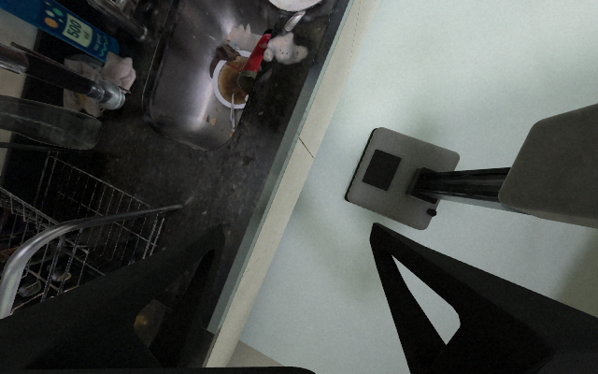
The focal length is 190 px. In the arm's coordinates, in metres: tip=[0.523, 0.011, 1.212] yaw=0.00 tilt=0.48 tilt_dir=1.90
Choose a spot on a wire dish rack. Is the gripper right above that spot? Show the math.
Wire dish rack: pixel (6, 297)
Going straight down, the gripper lands at: (326, 184)
Offset right in the picture ~ -0.392 m
Offset up in the picture ~ -0.119 m
Picture right, in the arm's axes = (cos(yaw), sin(yaw)) = (cos(0.00), sin(0.00)) = (1.000, 0.000)
Picture up, in the arm's axes = (-sin(yaw), cos(yaw)) = (0.000, 1.000)
Move = offset right * picture right + offset up * picture up = -0.392 * (1.000, 0.000) + (-0.119) * (0.000, 1.000) = (-0.392, -0.119) m
Goal = tip + move = (0.523, 0.011) + (-0.392, -0.119) = (0.131, -0.108) m
Distance to move = sqrt((-0.392)**2 + (-0.119)**2) = 0.410 m
Lined up (within 0.02 m)? 0.410 >= 0.02, so no
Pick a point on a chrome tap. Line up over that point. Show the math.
Chrome tap: pixel (24, 64)
Going straight down, the gripper lands at: (326, 184)
Offset right in the picture ~ -0.389 m
Offset up in the picture ~ 0.189 m
Picture right, in the arm's axes = (cos(yaw), sin(yaw)) = (cos(0.00), sin(0.00)) = (1.000, 0.000)
Picture up, in the arm's axes = (-sin(yaw), cos(yaw)) = (0.000, 1.000)
Move = offset right * picture right + offset up * picture up = -0.389 * (1.000, 0.000) + 0.189 * (0.000, 1.000) = (-0.389, 0.189) m
Goal = tip + move = (0.523, 0.011) + (-0.389, 0.189) = (0.134, 0.200) m
Distance to move = sqrt((-0.389)**2 + 0.189**2) = 0.432 m
Lined up to begin with (within 0.02 m)? 0.432 >= 0.02, so no
